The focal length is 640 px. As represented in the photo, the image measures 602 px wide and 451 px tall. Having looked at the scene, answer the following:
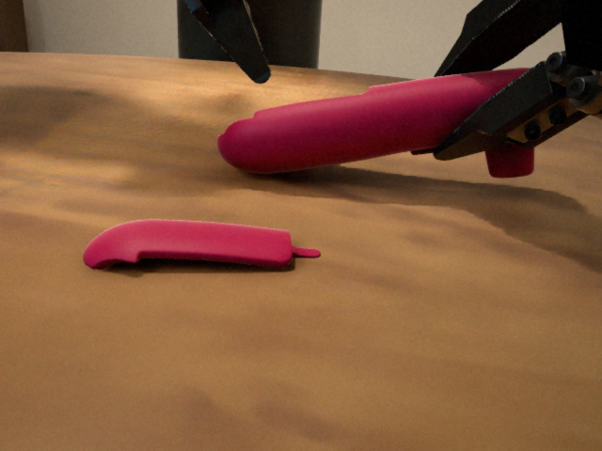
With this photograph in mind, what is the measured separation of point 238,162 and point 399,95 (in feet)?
0.22

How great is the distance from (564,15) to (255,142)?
0.23 meters

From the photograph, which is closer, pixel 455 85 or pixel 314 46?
pixel 455 85

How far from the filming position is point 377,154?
246 millimetres

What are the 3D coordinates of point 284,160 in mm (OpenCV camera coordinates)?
(-6, -25, 245)

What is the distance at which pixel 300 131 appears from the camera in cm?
23.9

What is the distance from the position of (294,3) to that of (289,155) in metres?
0.33

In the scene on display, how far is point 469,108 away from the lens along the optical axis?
0.23 meters

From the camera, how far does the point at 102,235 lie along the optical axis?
191mm

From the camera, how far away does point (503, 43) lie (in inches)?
9.16

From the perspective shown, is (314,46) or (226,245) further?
(314,46)

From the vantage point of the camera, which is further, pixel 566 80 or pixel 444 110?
pixel 444 110

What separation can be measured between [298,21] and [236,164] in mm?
323

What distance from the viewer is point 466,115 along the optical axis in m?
0.23

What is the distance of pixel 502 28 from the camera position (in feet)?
0.74

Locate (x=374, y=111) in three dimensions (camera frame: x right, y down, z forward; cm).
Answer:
(2.7, -4.2, 23.6)

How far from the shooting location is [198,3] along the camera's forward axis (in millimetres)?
244
